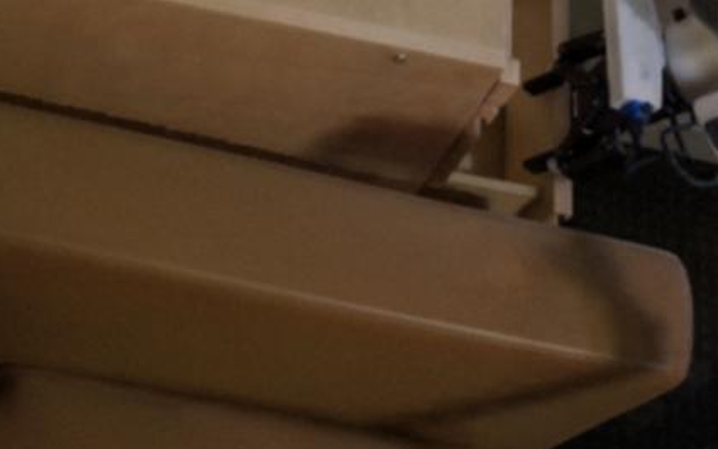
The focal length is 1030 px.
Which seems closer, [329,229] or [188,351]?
[329,229]

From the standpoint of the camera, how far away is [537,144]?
1086mm

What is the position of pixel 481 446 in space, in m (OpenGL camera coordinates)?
(0.117, -0.213, -1.007)

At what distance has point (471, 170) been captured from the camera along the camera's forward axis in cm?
115.8

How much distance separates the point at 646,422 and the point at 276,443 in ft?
2.520

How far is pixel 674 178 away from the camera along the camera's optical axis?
1.723 m

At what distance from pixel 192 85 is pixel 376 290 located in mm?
245

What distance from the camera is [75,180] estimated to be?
707 millimetres

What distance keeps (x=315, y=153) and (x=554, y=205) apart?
0.247m

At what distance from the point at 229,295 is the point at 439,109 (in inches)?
9.80

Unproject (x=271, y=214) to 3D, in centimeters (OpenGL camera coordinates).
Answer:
(-6.2, 0.7, -73.4)

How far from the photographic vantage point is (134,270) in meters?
0.702

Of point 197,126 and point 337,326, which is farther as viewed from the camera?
point 197,126

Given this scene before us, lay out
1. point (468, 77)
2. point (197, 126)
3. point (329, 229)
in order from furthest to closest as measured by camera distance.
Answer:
point (197, 126)
point (468, 77)
point (329, 229)

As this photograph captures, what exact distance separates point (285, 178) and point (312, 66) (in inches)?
4.24

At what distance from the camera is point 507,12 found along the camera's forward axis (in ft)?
2.835

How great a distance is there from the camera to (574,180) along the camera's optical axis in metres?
0.996

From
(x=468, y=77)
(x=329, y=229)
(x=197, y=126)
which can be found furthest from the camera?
(x=197, y=126)

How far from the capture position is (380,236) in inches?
29.44

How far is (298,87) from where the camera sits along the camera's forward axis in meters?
0.834

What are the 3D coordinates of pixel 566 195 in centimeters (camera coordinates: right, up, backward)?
(20.1, 2.8, -102.4)

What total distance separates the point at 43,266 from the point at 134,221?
0.252 feet
